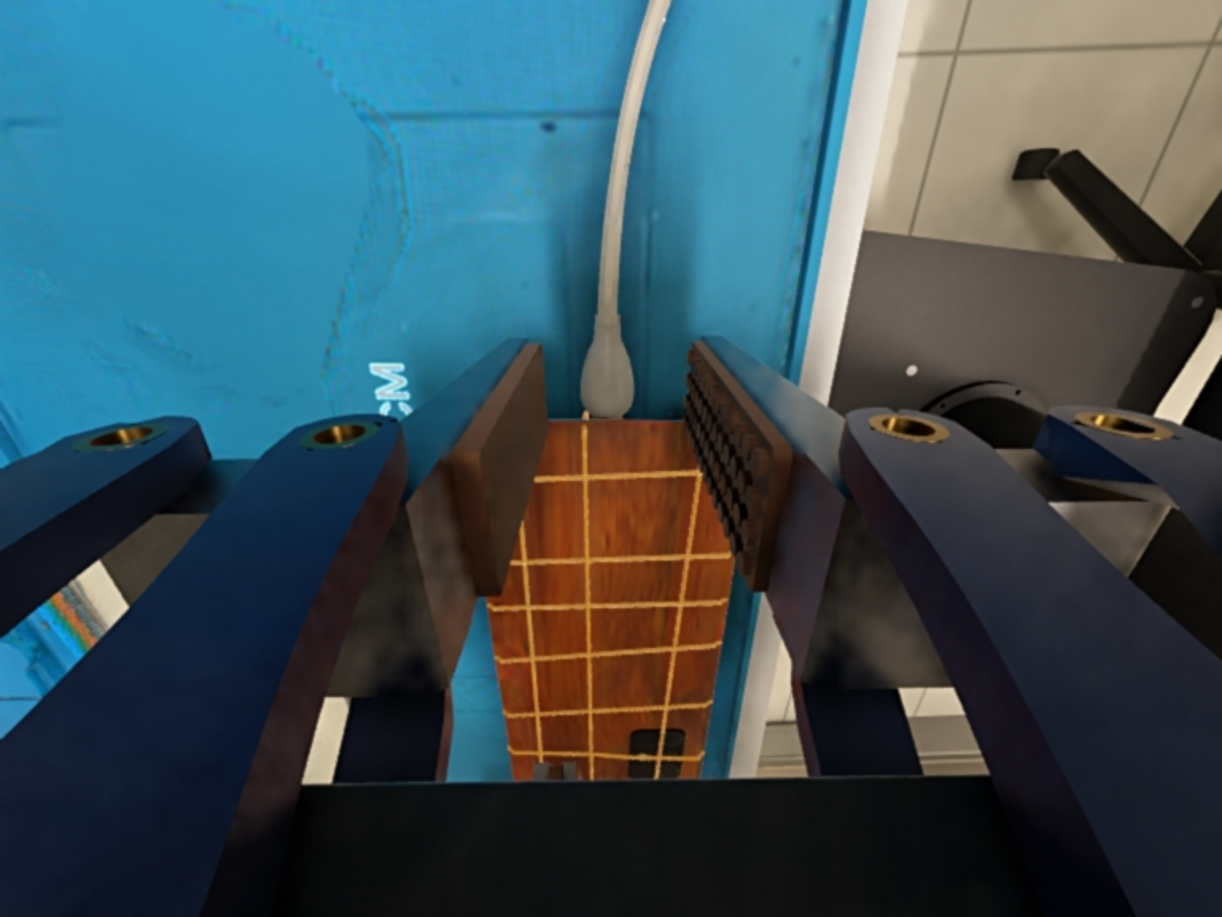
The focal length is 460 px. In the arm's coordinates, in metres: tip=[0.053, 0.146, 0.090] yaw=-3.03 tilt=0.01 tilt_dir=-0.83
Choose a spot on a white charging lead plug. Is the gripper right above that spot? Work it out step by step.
White charging lead plug: pixel (614, 374)
Spot straight below the gripper: (614, 370)
Offset right in the picture ≈ 0.000 m
Offset up in the picture ≈ -0.001 m
Picture right, in the arm's axes = (cos(yaw), sin(yaw)) = (cos(-3.03), sin(-3.03)) = (-0.994, -0.111)
Picture up, in the arm's axes = (-sin(yaw), cos(yaw)) = (0.111, -0.994)
Move = offset right × picture right + offset up × picture up = 0.000 × (-0.994, -0.111) + (-0.001) × (0.111, -0.994) = (0.000, 0.001) m
Target = tip + move = (0.053, 0.146) + (0.000, 0.001) = (0.053, 0.147) m
Distance to move = √(0.000² + 0.001²) = 0.001 m
Lined up (within 0.02 m)? 0.001 < 0.02, so yes
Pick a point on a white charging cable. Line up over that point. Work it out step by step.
White charging cable: pixel (648, 32)
Spot straight below the gripper: (614, 370)
Offset right in the picture ≈ 0.006 m
Offset up in the picture ≈ 0.065 m
Picture right, in the arm's axes = (cos(yaw), sin(yaw)) = (cos(-3.03), sin(-3.03)) = (-0.994, -0.111)
Picture up, in the arm's axes = (-sin(yaw), cos(yaw)) = (0.111, -0.994)
Move = offset right × picture right + offset up × picture up = 0.006 × (-0.994, -0.111) + 0.065 × (0.111, -0.994) = (0.001, -0.065) m
Target = tip + move = (0.053, 0.146) + (0.001, -0.065) = (0.054, 0.081) m
Distance to move = √(0.001² + (-0.065)²) = 0.065 m
Already lined up (within 0.02 m)? 0.065 ≥ 0.02, so no
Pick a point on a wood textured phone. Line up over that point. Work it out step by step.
Wood textured phone: pixel (669, 503)
Spot straight below the gripper: (614, 370)
Offset right in the picture ≈ 0.015 m
Offset up in the picture ≈ -0.038 m
Picture right, in the arm's axes = (cos(yaw), sin(yaw)) = (cos(-3.03), sin(-3.03)) = (-0.994, -0.111)
Picture up, in the arm's axes = (-sin(yaw), cos(yaw)) = (0.111, -0.994)
Move = offset right × picture right + offset up × picture up = 0.015 × (-0.994, -0.111) + (-0.038) × (0.111, -0.994) = (-0.019, 0.036) m
Target = tip + move = (0.053, 0.146) + (-0.019, 0.036) = (0.034, 0.182) m
Distance to move = √((-0.019)² + 0.036²) = 0.041 m
Already lined up (within 0.02 m)? 0.041 ≥ 0.02, so no
